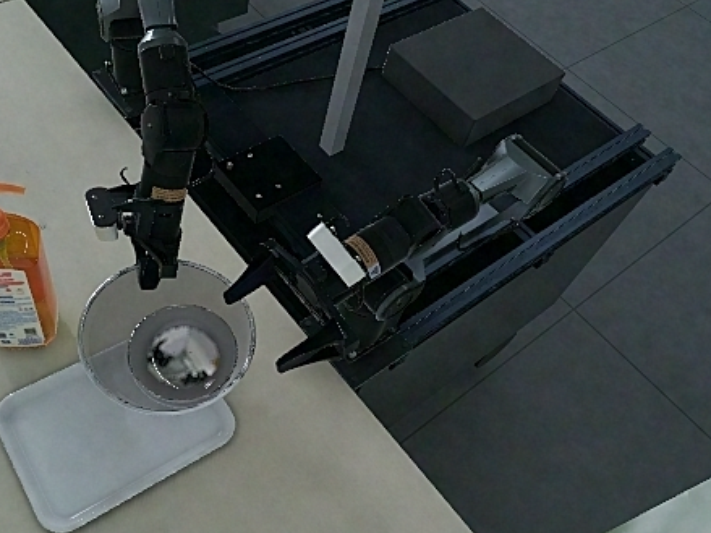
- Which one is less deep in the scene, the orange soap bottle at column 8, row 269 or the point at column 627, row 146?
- The orange soap bottle at column 8, row 269.
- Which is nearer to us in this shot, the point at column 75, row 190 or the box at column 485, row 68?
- The point at column 75, row 190.
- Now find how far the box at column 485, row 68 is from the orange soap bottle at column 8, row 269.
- Approximately 93.2 centimetres.
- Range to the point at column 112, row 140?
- Approximately 114.9 centimetres.
